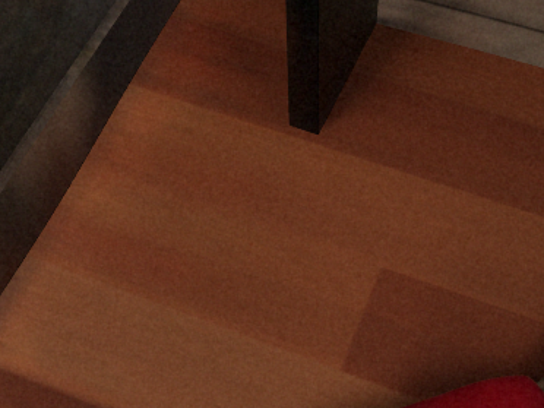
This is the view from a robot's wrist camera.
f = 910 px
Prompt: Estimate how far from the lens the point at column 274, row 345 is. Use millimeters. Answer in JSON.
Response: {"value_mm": 223}

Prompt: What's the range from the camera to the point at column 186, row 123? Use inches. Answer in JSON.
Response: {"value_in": 10.2}

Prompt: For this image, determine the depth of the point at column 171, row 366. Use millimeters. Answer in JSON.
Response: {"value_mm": 221}

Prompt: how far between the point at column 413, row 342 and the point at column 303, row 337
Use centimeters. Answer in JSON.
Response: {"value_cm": 2.7}

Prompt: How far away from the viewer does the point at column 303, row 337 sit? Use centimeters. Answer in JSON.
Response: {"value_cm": 22.4}

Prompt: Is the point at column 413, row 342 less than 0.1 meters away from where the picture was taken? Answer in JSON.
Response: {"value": false}

